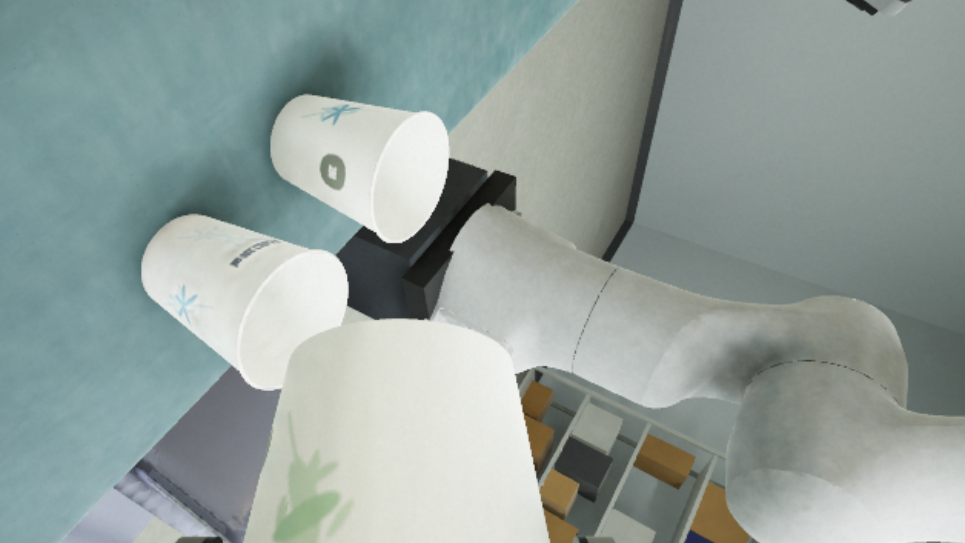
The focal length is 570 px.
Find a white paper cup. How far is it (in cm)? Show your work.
Position in the image: (386, 159)
Endpoints: (272, 157), (443, 182)
Size in pixels = sqrt((443 - 272)**2 + (182 - 157)**2) = 173 px
Physical size ~ 9.9 cm
Distance from the camera = focal length * physical size / size in pixels = 570 * 9.9 / 173 = 32.6 cm
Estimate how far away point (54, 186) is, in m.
0.23
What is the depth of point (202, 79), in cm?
26.8
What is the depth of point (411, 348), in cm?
10.8
